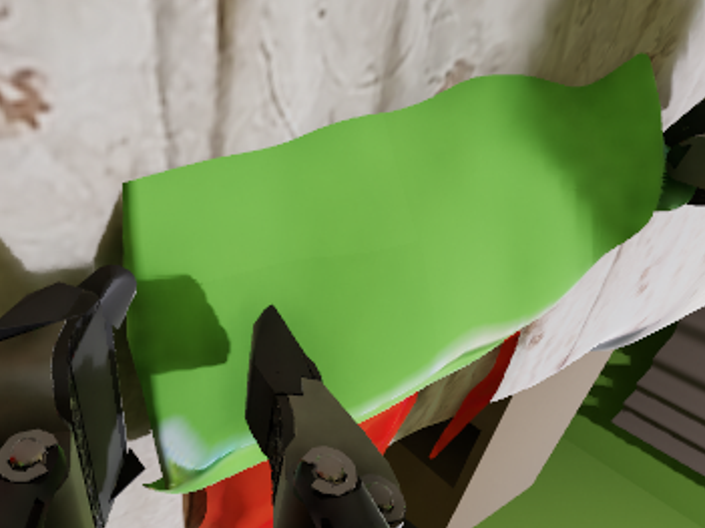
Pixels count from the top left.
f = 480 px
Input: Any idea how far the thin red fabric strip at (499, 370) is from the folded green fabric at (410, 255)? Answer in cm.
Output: 21.6
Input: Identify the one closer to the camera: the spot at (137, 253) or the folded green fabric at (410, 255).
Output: spot at (137, 253)
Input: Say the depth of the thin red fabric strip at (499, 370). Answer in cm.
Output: 35.4
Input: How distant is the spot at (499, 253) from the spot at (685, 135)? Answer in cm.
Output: 16.4
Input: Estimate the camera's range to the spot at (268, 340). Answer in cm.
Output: 11.1
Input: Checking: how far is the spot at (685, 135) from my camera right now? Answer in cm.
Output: 30.6
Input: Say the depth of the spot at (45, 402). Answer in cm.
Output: 6.5
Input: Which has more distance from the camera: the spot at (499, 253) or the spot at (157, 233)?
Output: spot at (499, 253)
